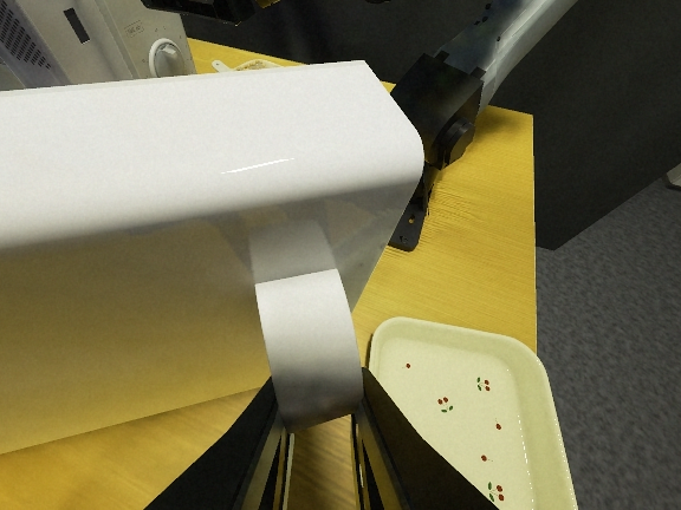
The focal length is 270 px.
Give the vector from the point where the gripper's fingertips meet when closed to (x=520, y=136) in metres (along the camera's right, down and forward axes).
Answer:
(0.300, -0.243, 0.403)

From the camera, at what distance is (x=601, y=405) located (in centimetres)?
102.4

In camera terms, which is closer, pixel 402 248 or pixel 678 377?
pixel 402 248

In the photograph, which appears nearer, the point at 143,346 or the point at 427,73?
the point at 143,346

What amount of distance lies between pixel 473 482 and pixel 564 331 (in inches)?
46.90

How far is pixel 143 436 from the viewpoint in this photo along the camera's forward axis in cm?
20.8

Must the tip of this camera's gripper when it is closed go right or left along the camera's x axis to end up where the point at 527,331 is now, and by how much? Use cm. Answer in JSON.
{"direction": "right", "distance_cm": 19.5}

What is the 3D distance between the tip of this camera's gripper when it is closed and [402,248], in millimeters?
264

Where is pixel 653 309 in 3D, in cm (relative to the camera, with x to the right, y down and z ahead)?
(123.6, 21.8, 125.6)

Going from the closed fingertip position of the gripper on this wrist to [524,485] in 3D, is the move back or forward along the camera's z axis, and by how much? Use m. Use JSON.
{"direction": "forward", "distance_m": 0.142}

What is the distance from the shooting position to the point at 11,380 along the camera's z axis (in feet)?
0.227

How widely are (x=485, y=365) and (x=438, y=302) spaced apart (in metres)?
0.070

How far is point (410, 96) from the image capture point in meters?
0.265

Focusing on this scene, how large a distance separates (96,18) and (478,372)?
1.483 feet

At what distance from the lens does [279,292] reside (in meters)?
0.063

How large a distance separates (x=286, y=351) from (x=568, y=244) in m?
1.693

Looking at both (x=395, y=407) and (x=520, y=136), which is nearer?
(x=395, y=407)

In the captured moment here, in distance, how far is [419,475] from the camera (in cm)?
4.7

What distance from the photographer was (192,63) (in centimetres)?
28.4

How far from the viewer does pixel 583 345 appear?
1.134m

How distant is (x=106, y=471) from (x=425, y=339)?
0.953 ft

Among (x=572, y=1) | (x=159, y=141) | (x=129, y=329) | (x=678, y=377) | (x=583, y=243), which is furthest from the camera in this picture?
(x=583, y=243)

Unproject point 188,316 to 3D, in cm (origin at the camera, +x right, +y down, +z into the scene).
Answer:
(-4.1, 1.6, 6.8)

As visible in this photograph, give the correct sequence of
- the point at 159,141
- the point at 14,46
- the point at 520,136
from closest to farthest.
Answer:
the point at 159,141 < the point at 14,46 < the point at 520,136

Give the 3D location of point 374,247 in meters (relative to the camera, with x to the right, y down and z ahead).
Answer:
(0.007, -0.002, 0.065)

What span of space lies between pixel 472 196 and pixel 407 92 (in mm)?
194

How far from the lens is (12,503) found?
6.90 inches
